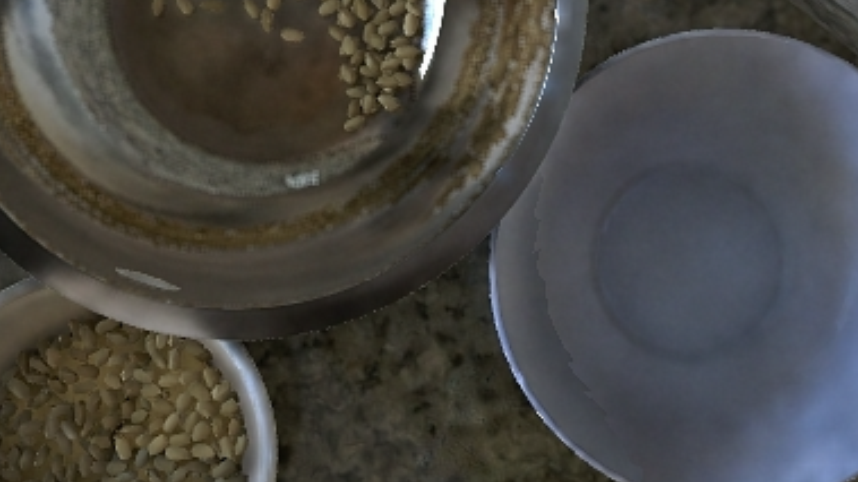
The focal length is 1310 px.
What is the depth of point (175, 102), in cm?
52.8
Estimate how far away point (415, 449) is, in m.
0.521
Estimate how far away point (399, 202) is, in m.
0.494
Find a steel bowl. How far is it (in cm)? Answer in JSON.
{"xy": [91, 164], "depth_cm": 50.6}
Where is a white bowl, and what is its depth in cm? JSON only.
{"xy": [741, 360], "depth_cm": 51.5}
